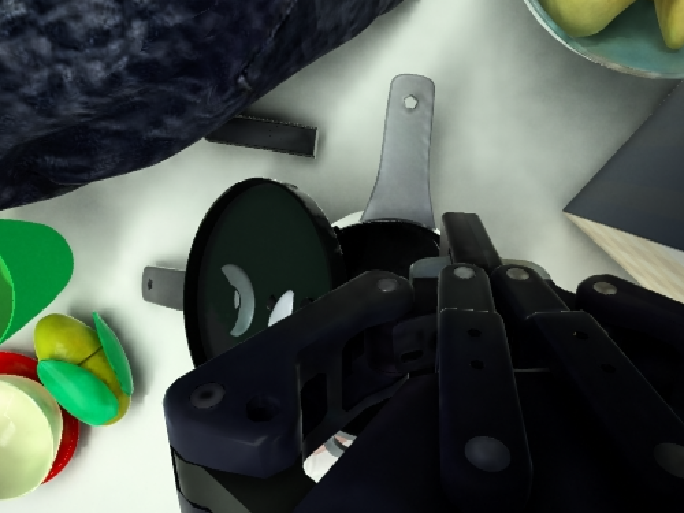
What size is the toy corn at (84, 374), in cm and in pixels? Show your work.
Real span ≈ 6.5 cm
Opposite edges: (77, 320), (91, 425)
Span in pixels = sqrt((91 - 77)^2 + (425 - 320)^2) = 106 px
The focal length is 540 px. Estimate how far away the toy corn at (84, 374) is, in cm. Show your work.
Distance from the camera = focal length * real span / span in pixels = 540 * 6.5 / 106 = 33.1 cm
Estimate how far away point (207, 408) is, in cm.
8.4
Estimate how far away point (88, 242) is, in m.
0.35
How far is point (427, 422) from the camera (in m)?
0.09
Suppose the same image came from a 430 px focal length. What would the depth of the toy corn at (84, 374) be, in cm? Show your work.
Distance from the camera = focal length * real span / span in pixels = 430 * 6.5 / 106 = 26.4 cm
